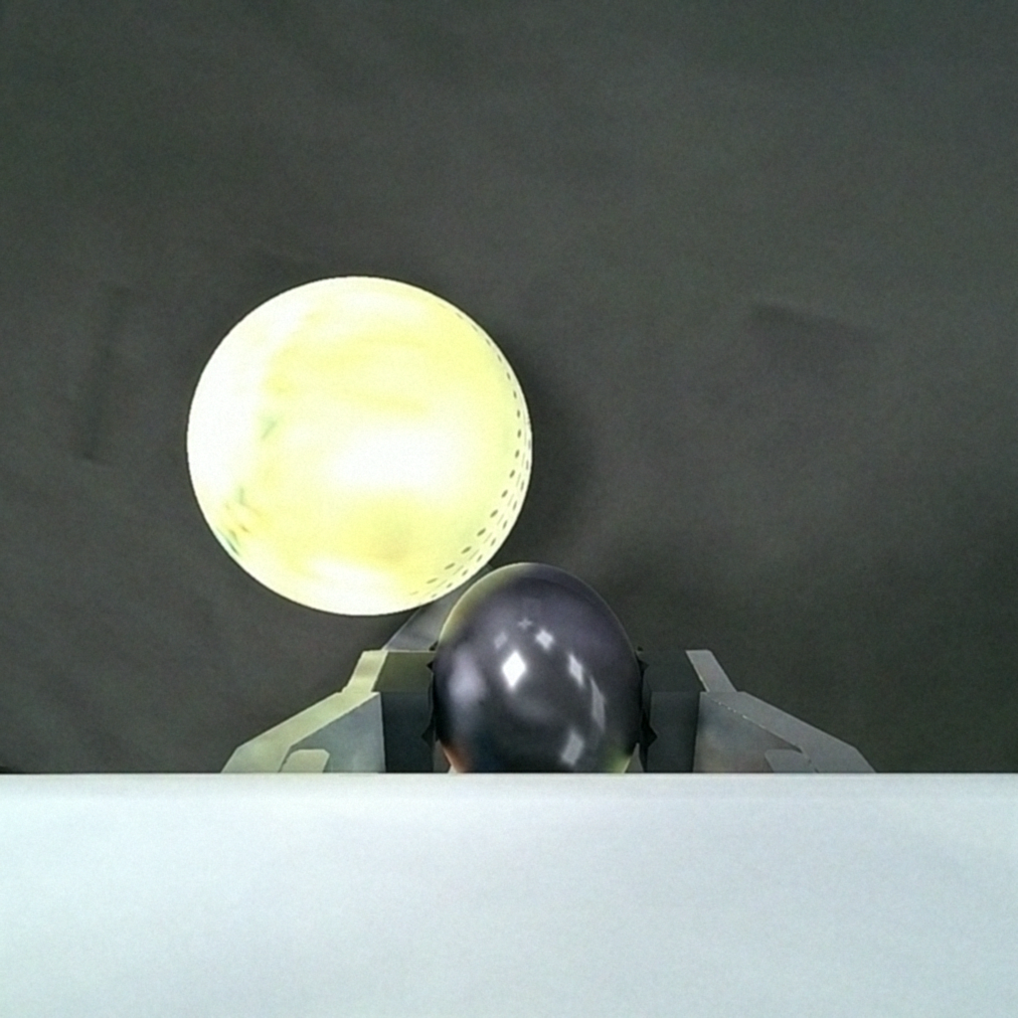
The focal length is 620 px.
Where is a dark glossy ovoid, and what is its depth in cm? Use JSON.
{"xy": [561, 651], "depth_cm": 9.9}
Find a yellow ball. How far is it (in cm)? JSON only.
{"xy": [346, 460], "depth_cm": 13.4}
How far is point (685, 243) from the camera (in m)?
0.200
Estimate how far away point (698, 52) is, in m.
0.180
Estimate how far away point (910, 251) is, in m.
0.200
